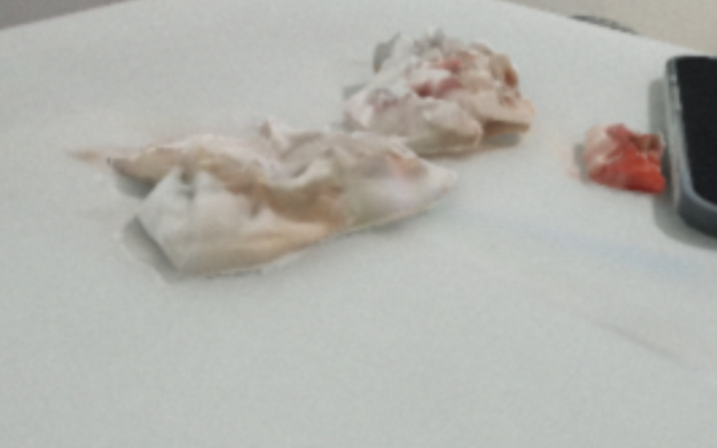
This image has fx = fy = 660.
Between pixel x=396, y=76 and the small red tissue wad at x=632, y=162, what's closest to the camera? -> the small red tissue wad at x=632, y=162
Work out how far the crumpled stained tissue at x=431, y=73 is from the camera's viewpoint. In centimeters, please. Round it. -> roughly 29 cm
how far is it the crumpled stained tissue at x=431, y=73 to the small red tissue wad at x=632, y=162
In centimeters, please. Round it. -> roughly 9 cm
Which is nearer to the camera, would you say: pixel x=194, y=215 or pixel x=589, y=138? -> pixel x=194, y=215
